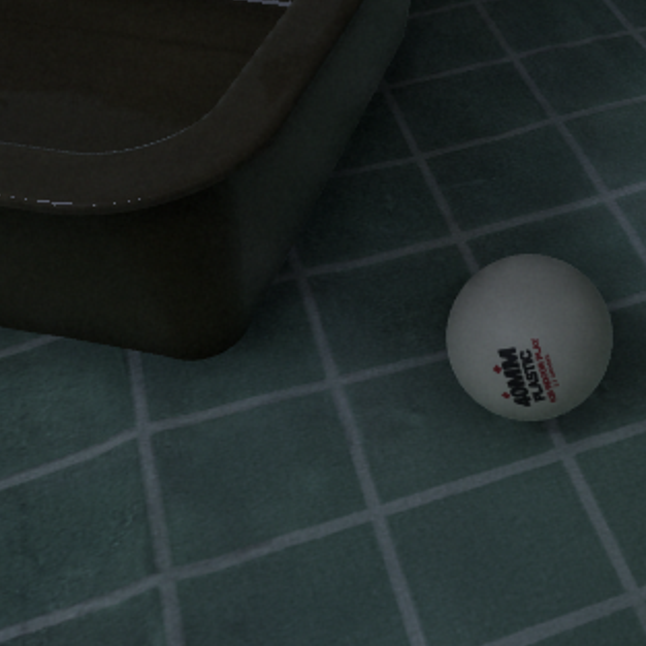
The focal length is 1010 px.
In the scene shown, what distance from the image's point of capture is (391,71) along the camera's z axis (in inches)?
13.95

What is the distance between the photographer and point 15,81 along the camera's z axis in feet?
1.21

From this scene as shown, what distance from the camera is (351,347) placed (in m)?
0.27

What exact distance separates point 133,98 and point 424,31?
0.10 meters

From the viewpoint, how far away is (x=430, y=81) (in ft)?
1.14

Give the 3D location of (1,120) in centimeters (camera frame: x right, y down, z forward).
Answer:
(-10.4, -6.8, 35.4)

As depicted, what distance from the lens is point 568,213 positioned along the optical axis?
295 millimetres

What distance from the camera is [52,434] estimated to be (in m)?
0.27

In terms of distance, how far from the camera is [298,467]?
0.827ft

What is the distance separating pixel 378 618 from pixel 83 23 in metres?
0.26

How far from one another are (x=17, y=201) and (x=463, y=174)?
15.8 centimetres

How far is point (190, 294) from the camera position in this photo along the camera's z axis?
9.65 inches

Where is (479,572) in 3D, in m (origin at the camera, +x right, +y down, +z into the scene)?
(0.035, 0.055, 0.227)
